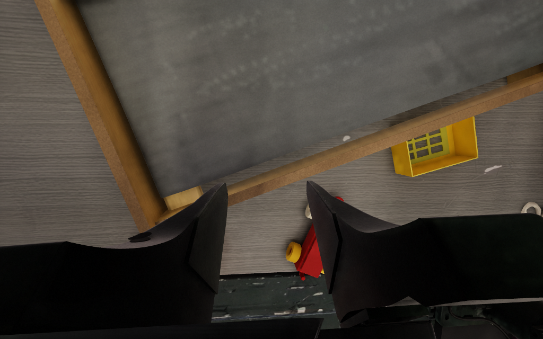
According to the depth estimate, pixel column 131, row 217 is 30.1cm from the camera.
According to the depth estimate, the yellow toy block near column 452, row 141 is 33.4cm from the camera.
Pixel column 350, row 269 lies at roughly 8.4cm from the camera.
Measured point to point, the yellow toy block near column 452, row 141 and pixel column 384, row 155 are 10.3cm apart.
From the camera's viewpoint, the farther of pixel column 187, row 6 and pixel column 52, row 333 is pixel column 187, row 6.
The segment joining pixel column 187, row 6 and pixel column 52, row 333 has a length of 24.7cm.
